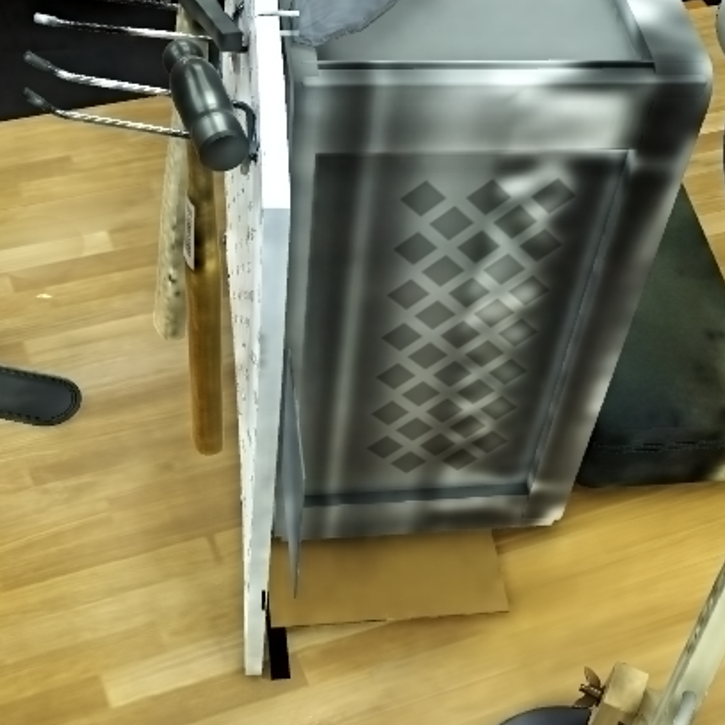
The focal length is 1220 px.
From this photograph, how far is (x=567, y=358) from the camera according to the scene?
2.512 ft

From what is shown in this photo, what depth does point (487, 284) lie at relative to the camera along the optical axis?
28.03 inches

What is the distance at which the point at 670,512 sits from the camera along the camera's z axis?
92.0 cm

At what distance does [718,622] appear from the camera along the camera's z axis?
0.50 m

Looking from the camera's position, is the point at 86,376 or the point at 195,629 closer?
the point at 195,629

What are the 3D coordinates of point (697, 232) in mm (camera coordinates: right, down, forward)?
(279, -108, 1022)

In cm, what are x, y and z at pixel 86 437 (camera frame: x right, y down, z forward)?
(-20.9, 5.7, 92.5)

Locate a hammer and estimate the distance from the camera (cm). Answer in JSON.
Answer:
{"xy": [212, 146], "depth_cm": 58.9}

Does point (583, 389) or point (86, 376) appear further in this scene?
point (86, 376)

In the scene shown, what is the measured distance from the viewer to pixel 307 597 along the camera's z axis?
84.2 cm

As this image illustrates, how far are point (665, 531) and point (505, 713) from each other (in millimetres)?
201

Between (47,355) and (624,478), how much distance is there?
0.46 metres

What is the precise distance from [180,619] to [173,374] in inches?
8.70

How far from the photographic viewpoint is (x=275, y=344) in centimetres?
56.2

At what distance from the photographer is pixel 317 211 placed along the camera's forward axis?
0.65 meters

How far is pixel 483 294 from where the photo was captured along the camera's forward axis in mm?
718

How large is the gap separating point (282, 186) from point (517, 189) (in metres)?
0.19

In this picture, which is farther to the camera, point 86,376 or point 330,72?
point 86,376
